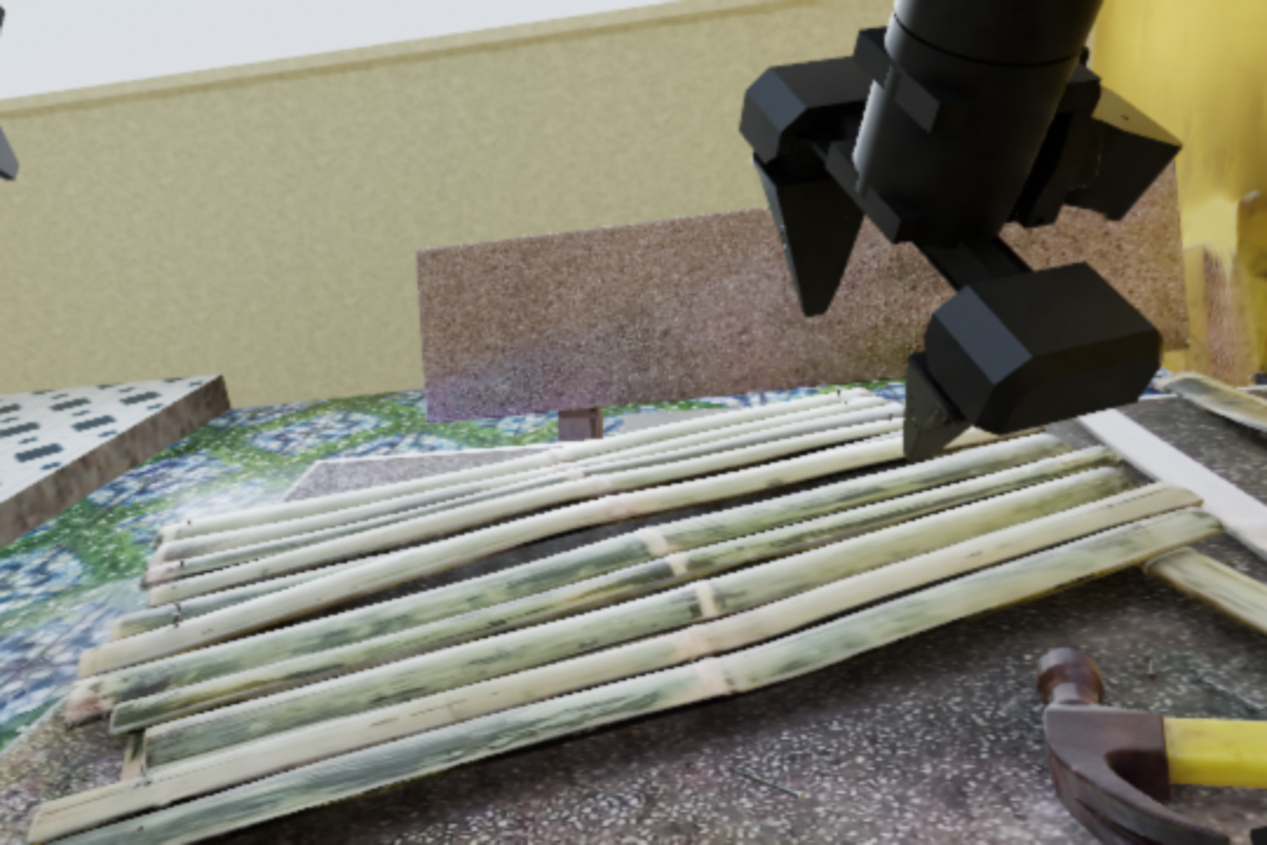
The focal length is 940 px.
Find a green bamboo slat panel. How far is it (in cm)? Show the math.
Pixel: (1017, 501)
Edge pixels: (70, 686), (1205, 511)
Apparent size = √((1205 - 70)² + (686 - 511)²) = 1148 px
Physical size ≈ 60.9 cm
Distance from the camera = focal length × physical size / apparent size = 940 × 60.9 / 1148 = 49.9 cm
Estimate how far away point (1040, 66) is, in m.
0.27
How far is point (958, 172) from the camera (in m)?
0.30
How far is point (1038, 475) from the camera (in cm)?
57.9
